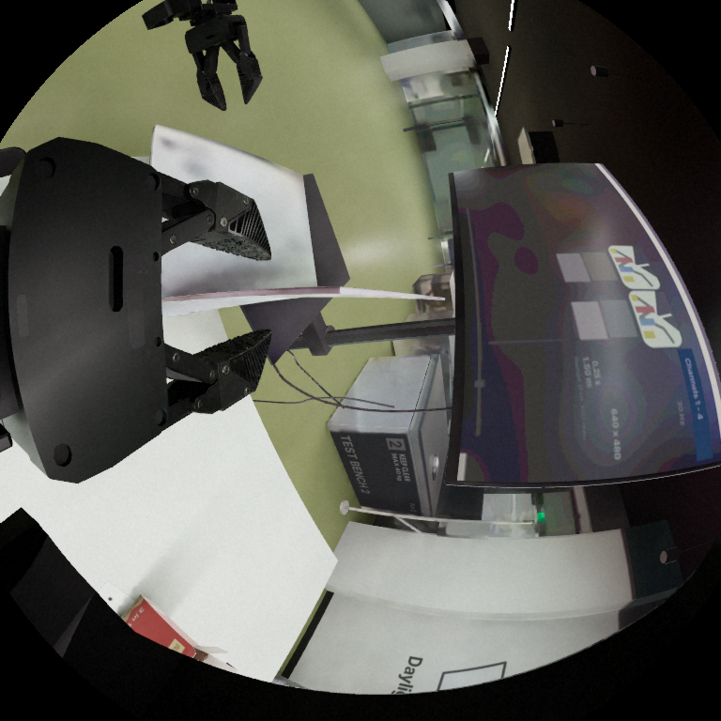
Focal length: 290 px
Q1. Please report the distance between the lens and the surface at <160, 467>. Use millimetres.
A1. About 360 mm.

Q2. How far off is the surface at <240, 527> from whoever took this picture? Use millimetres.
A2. About 495 mm.

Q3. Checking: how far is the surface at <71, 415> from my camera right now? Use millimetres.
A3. About 40 mm.

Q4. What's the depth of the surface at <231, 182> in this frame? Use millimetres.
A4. About 362 mm.

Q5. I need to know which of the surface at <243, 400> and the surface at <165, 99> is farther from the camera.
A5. The surface at <165, 99>.

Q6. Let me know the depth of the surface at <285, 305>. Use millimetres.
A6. About 506 mm.

